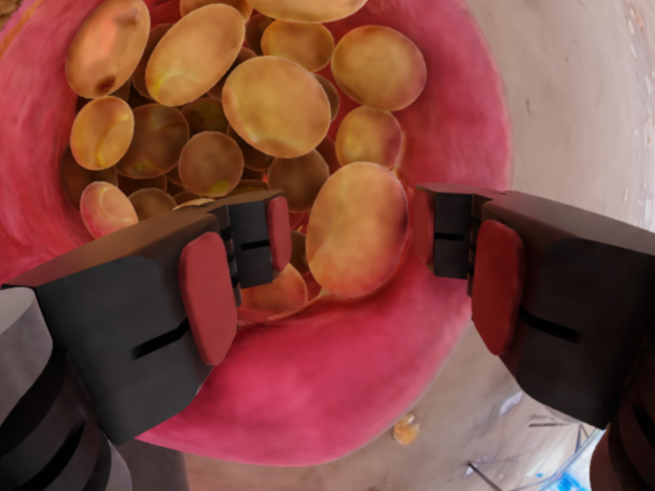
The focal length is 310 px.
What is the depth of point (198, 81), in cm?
13.6
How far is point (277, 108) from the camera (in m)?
0.145
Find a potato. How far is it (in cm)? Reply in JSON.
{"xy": [345, 236], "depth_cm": 16.6}
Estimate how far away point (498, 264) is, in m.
0.071
